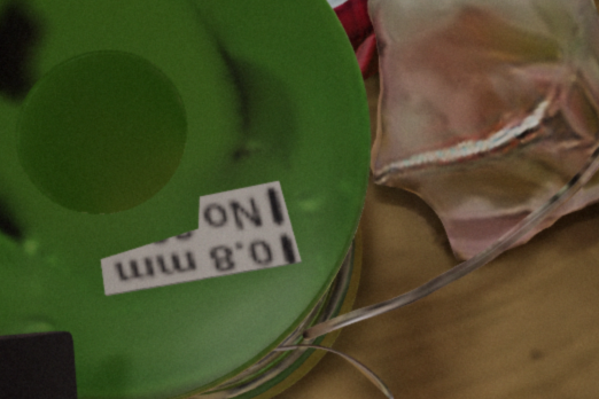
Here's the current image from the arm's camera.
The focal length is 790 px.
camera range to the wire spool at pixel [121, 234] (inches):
5.5
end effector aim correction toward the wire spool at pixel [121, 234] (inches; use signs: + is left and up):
[1.8, 0.4]
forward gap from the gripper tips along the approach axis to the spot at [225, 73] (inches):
1.9
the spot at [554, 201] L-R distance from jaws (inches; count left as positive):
-1.6
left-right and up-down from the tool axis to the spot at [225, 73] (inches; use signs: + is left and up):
[1.1, 1.5]
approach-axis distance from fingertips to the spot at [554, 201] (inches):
2.6
